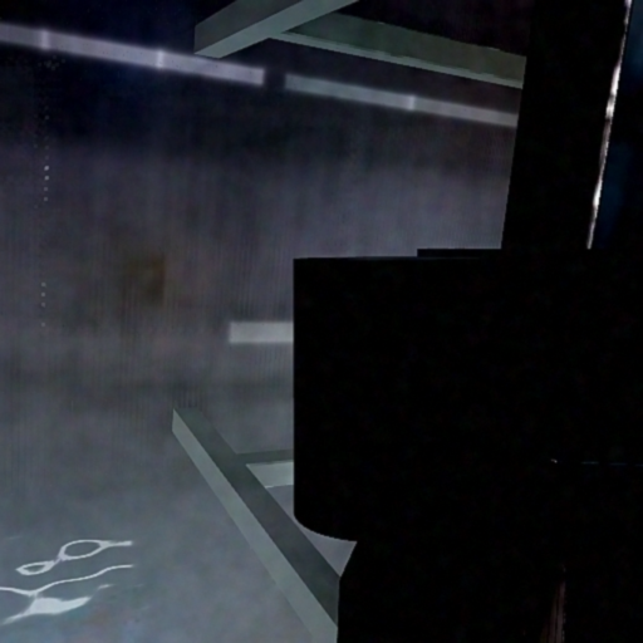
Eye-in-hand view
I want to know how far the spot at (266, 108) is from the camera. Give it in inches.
32.5

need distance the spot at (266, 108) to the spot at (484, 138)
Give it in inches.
13.2

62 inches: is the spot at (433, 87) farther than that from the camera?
No

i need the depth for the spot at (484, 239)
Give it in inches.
39.9

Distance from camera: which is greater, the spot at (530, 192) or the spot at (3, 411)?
spot at (3, 411)

